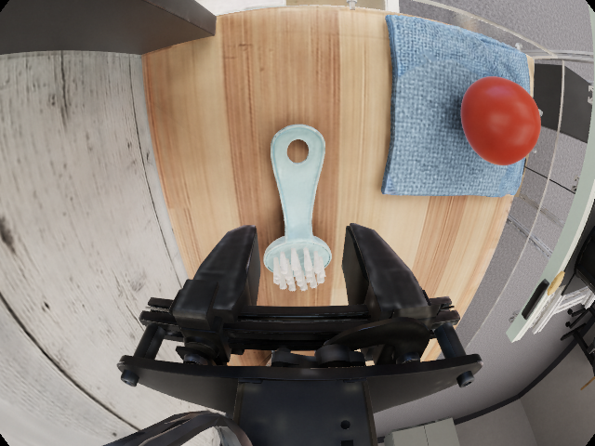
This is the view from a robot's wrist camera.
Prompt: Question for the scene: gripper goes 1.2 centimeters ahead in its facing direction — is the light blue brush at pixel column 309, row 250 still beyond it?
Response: Yes.

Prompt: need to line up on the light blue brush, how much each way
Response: 0.5 centimeters right, 2.3 centimeters down.

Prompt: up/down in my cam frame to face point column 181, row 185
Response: Up.

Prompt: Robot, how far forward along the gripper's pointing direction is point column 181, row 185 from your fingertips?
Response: About 4.9 centimeters.

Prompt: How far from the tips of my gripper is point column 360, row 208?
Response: About 5.9 centimeters.

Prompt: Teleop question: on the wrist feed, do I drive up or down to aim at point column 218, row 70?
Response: Up.

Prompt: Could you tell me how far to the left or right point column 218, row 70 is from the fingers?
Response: 4.3 centimeters left.

